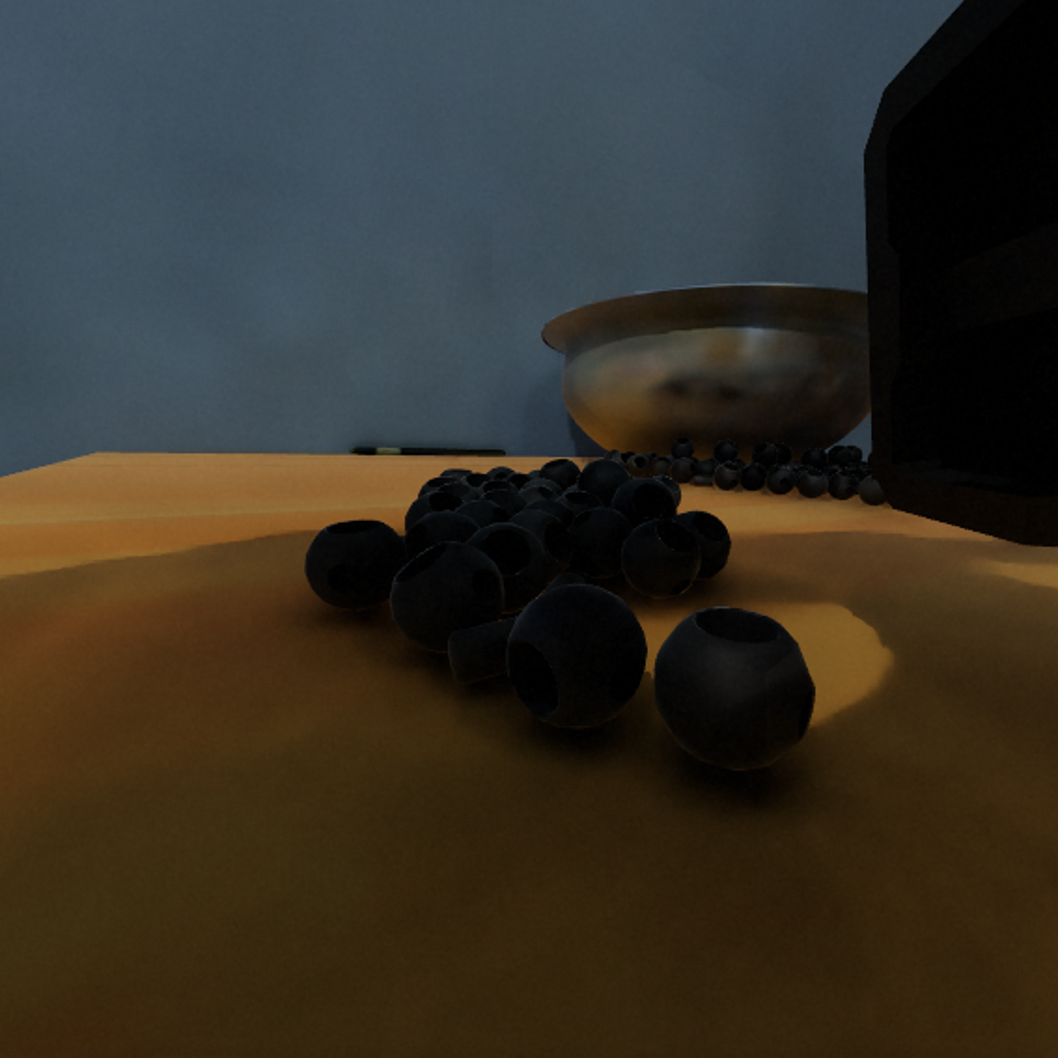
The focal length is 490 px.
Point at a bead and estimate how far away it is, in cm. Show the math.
Pixel: (564, 652)
Edges: (576, 584), (576, 729)
Apparent span = 729 − 584 = 145 px
Real span ≈ 1.7 cm
Distance from the camera = focal length × real span ÷ apparent span = 490 × 1.7 ÷ 145 = 5.7 cm
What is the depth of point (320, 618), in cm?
9.3
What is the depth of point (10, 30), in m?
0.317
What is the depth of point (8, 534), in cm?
13.8
